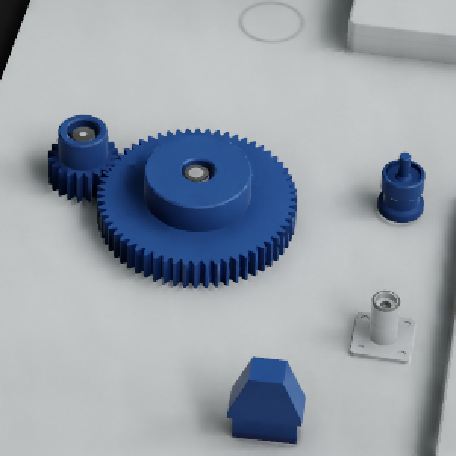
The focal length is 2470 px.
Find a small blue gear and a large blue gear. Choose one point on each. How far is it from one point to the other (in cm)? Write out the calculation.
Small blue gear: pixel (81, 165), depth ≈ 77.6 cm
Large blue gear: pixel (153, 188), depth ≈ 75.6 cm
Offset across the image ≈ 2.3 cm
Depth offset = 77.6 - 75.6 = 2.0 cm
Straight-line distance = sqrt(offset across the image^2 + depth offset^2) = sqrt(2.3^2 + 2.0^2) = 3.0 cm
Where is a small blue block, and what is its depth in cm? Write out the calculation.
Position in the image: (279, 397)
Edges: (230, 395), (304, 403)
Size in the image = sqrt((304 - 230)^2 + (403 - 395)^2) = 74 px
Actual size ≈ 2.1 cm
Distance = focal length * actual size / size in the image = 2470 * 2.1 / 74 = 70.1 cm
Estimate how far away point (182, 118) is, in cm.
81.2
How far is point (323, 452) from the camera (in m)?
0.702
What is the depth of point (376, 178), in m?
0.789
